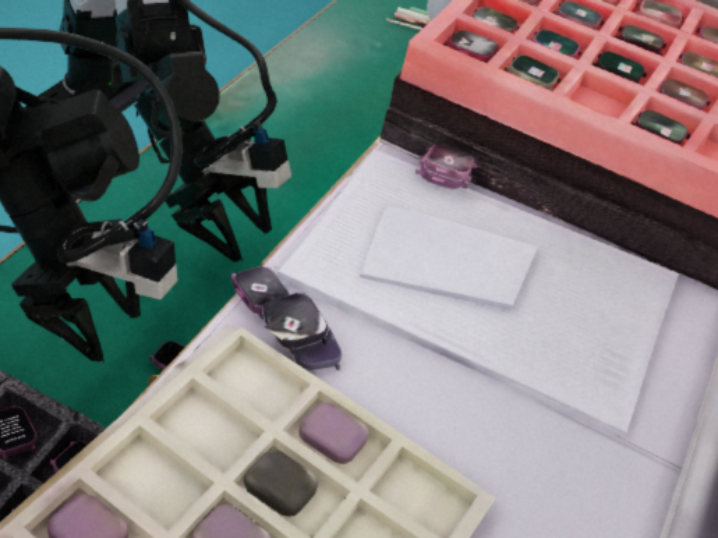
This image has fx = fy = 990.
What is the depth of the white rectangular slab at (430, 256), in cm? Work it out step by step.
Real span ≈ 13.5 cm
Opposite edges: (372, 240), (522, 282)
Span in pixels = √((522 - 372)² + (282 - 240)²) = 156 px
Distance = focal length × real span / span in pixels = 990 × 13.5 / 156 = 85.7 cm
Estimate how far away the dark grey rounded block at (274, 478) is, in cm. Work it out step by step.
Real span ≈ 4.5 cm
Opposite edges: (253, 463), (307, 502)
Span in pixels = √((307 - 253)² + (502 - 463)²) = 67 px
Distance = focal length × real span / span in pixels = 990 × 4.5 / 67 = 66.5 cm
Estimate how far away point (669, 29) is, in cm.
103.1
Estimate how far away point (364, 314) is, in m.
0.81
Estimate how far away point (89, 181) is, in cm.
83.9
